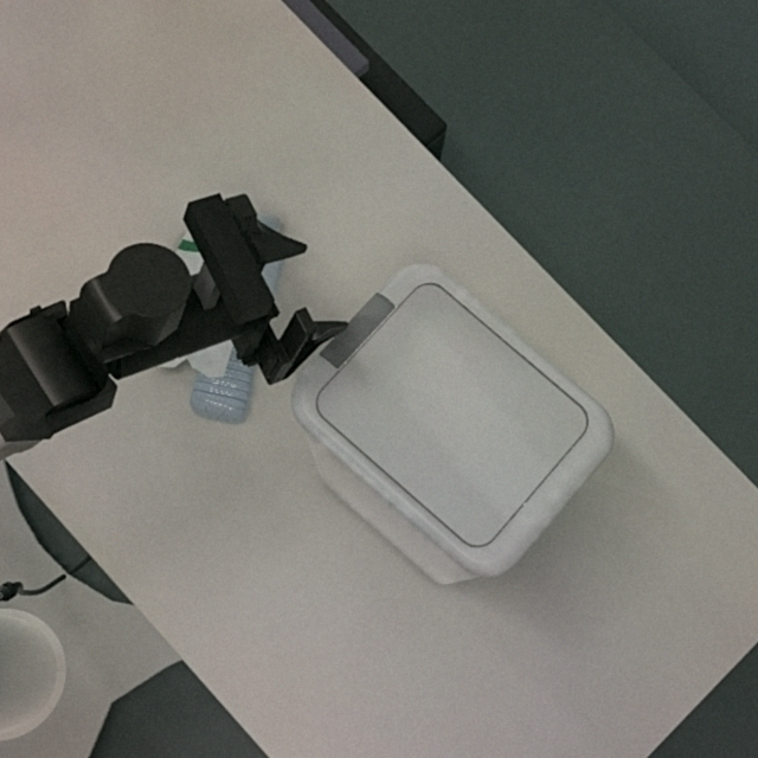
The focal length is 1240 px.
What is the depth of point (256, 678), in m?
1.332
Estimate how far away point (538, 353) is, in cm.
108.0
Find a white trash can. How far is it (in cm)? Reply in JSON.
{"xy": [434, 442], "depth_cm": 105.2}
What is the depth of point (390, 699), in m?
1.338
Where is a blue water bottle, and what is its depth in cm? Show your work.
Position in the image: (236, 393)
Edges: (195, 377), (252, 390)
Apparent size = √((252 − 195)² + (390 − 377)²) = 58 px
Physical size ≈ 6.3 cm
Depth = focal length × physical size / apparent size = 1240 × 6.3 / 58 = 134.7 cm
